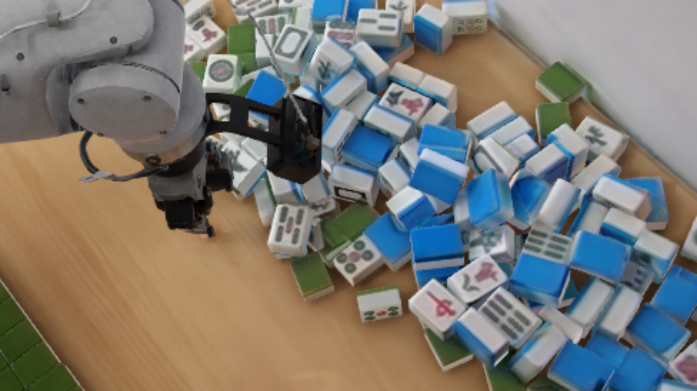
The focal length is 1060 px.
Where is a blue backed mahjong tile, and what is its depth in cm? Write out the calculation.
Position in the image: (427, 253)
Edge pixels: (412, 250), (462, 244)
Size in pixels = √((462 − 412)² + (250 − 244)²) = 50 px
Real size ≈ 4.3 cm
Depth = focal length × real size / size in pixels = 1060 × 4.3 / 50 = 91.2 cm
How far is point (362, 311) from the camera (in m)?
0.92
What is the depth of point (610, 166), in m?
0.93
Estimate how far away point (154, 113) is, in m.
0.72
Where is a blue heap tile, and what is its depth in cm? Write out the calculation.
Position in the image: (497, 200)
Edge pixels: (485, 171), (493, 228)
Size in pixels = √((493 − 485)² + (228 − 171)²) = 58 px
Real size ≈ 4.9 cm
Depth = focal length × real size / size in pixels = 1060 × 4.9 / 58 = 89.6 cm
